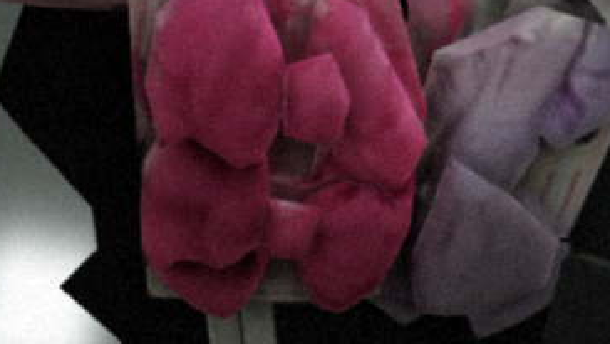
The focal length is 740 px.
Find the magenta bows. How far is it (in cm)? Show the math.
Position in the image: (248, 163)
Edge pixels: (132, 73), (413, 58)
Size in pixels = √((413 - 132)² + (73 - 58)²) = 281 px
Actual size ≈ 7.0 cm
Depth = focal length · actual size / size in pixels = 740 · 7.0 / 281 = 18.4 cm
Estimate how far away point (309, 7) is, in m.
0.18
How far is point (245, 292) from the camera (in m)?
0.21
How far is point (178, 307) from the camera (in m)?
0.23
